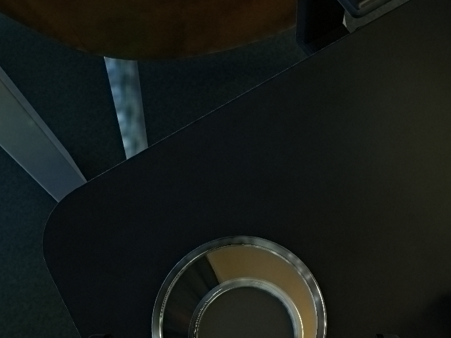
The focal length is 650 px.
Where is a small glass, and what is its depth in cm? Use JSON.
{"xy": [223, 304], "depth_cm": 21.4}
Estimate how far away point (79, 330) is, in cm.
22.1
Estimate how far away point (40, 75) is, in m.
1.142
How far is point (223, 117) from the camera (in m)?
0.251
